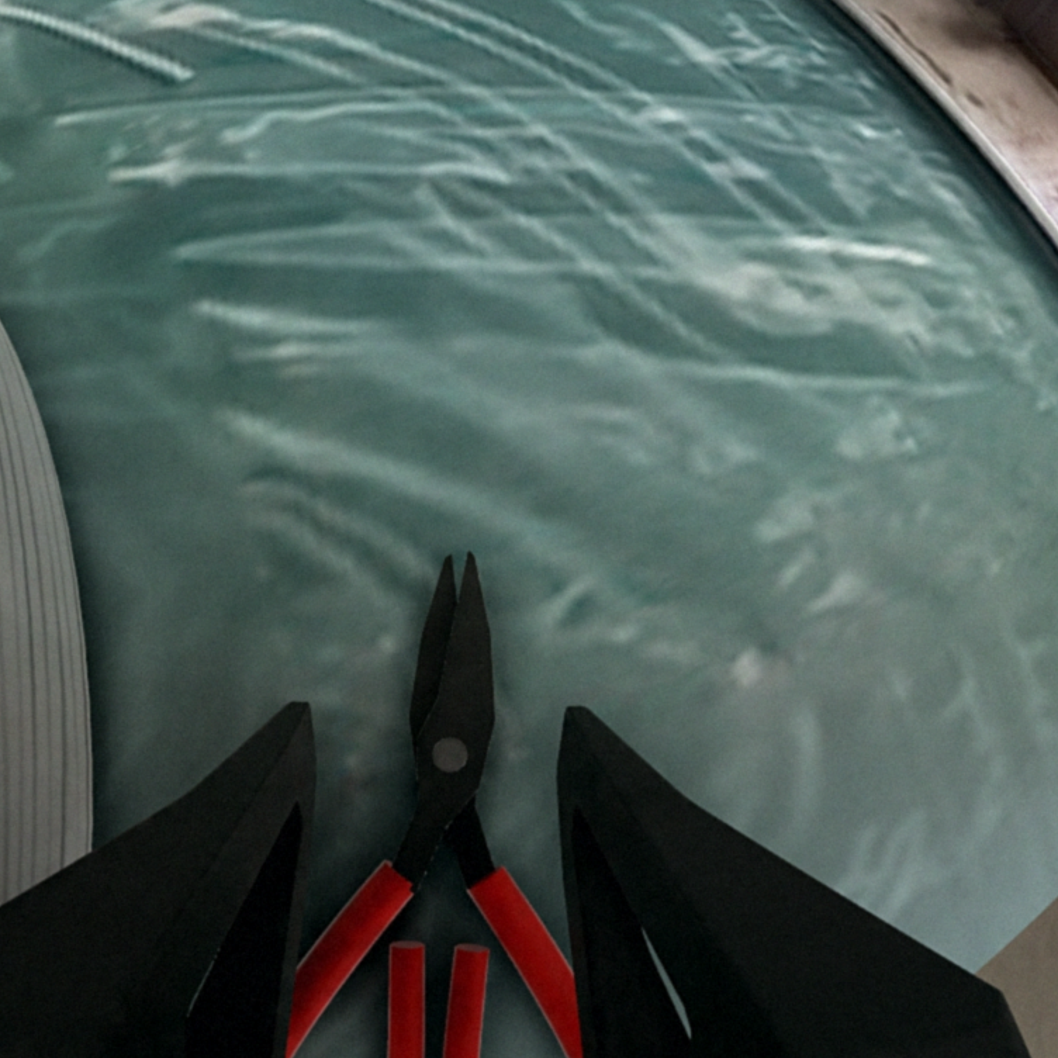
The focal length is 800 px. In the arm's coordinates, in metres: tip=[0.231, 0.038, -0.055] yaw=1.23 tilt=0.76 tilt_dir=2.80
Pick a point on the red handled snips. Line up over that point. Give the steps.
Red handled snips: at (460, 749)
Where the gripper would land: (436, 738)
Gap right in the picture ≈ 0.003 m
Gap up in the picture ≈ -0.001 m
Picture right, in the arm's axes = (cos(yaw), sin(yaw)) = (cos(1.23), sin(1.23)) = (0.334, 0.942)
Picture up, in the arm's axes = (-sin(yaw), cos(yaw)) = (-0.942, 0.334)
Move = gap right * picture right + gap up * picture up = 0.003 * (0.334, 0.942) + (-0.001) * (-0.942, 0.334) = (0.002, 0.002) m
Target = tip + move = (0.231, 0.038) + (0.002, 0.002) = (0.233, 0.040) m
Distance to move = sqrt(0.002^2 + 0.002^2) = 0.003 m
Already lined up (within 0.02 m)? 0.003 < 0.02, so yes
